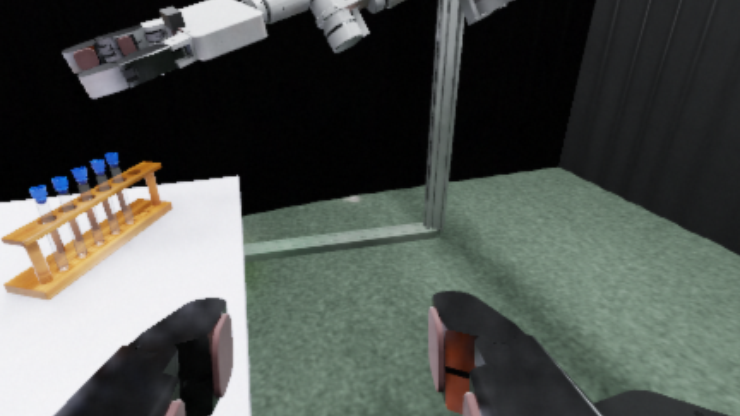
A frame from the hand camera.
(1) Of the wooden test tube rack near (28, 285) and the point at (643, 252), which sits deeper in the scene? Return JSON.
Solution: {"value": "point at (643, 252)"}
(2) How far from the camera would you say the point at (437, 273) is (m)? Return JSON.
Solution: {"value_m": 1.48}
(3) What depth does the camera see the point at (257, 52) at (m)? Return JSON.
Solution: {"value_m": 1.56}
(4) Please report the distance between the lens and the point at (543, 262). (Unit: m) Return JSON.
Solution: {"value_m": 1.54}
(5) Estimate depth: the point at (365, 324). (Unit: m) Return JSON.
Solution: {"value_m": 1.24}
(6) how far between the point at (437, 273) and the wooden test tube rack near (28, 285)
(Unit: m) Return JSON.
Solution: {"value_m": 1.22}
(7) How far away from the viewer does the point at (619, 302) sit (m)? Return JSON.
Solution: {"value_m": 1.36}
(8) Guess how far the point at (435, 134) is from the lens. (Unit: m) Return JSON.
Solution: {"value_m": 1.49}
